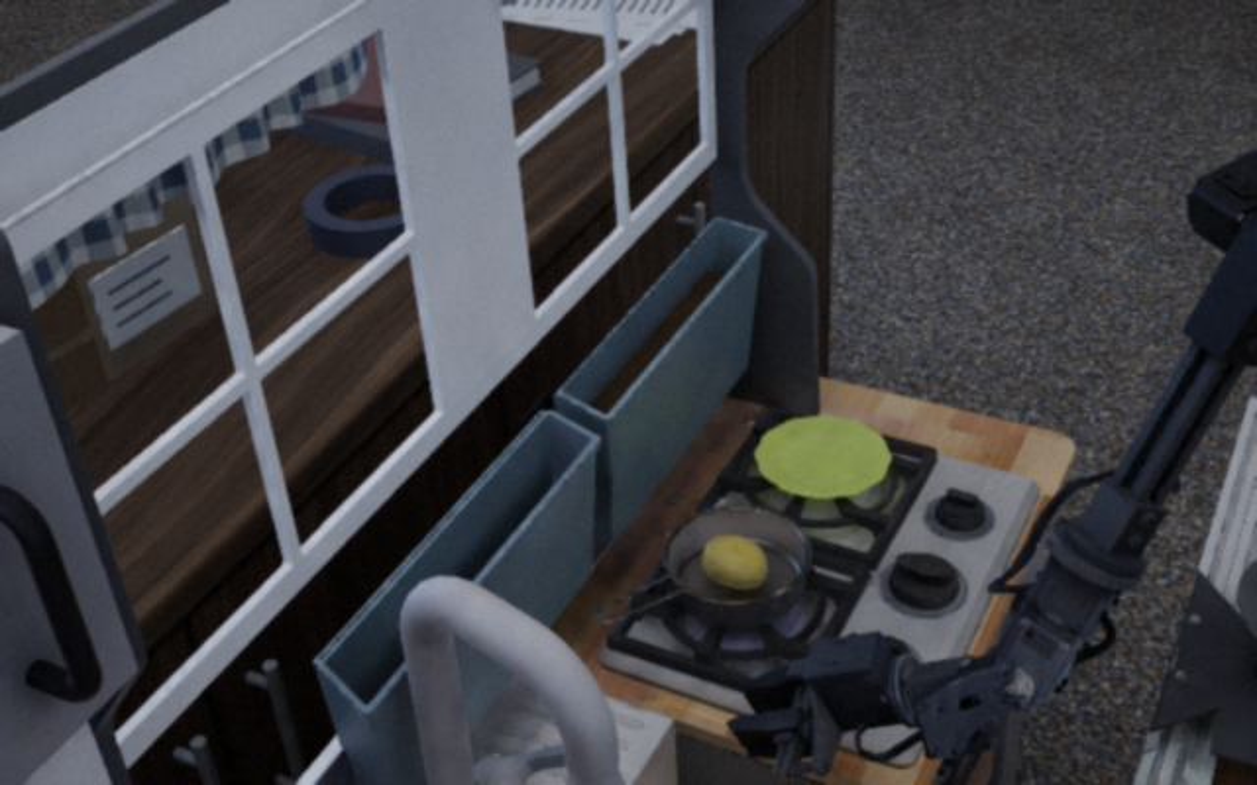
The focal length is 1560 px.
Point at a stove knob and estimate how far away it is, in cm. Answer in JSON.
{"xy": [935, 589], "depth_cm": 103.5}
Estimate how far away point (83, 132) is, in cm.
58.6
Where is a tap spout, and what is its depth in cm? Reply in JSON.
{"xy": [531, 660], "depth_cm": 70.2}
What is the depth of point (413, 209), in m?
0.80
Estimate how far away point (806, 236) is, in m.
1.80
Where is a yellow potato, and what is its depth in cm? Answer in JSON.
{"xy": [749, 566], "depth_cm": 101.0}
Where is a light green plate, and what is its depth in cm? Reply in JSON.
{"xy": [806, 456], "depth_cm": 113.8}
